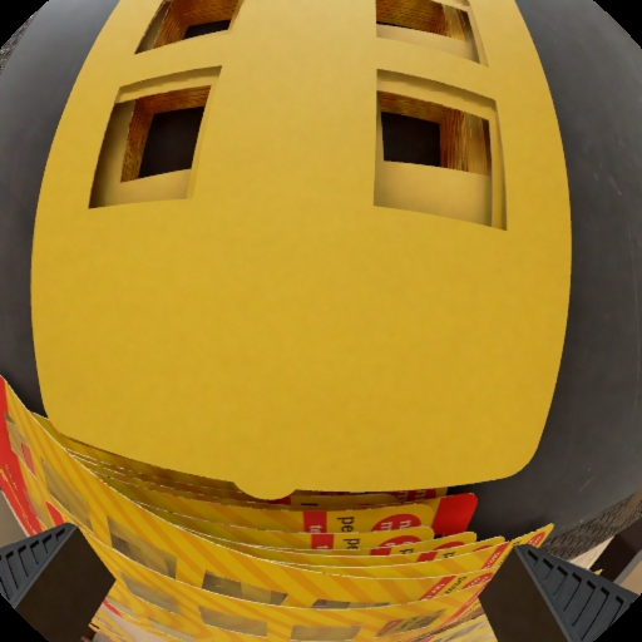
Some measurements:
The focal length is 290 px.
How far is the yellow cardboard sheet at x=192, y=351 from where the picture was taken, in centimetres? 6 centimetres
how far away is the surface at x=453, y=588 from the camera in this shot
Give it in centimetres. 10 centimetres
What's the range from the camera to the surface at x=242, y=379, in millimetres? 63 millimetres
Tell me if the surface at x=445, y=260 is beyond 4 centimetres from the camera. Yes
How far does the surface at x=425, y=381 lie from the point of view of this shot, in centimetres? 6 centimetres
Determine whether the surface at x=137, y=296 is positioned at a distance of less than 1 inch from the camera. No
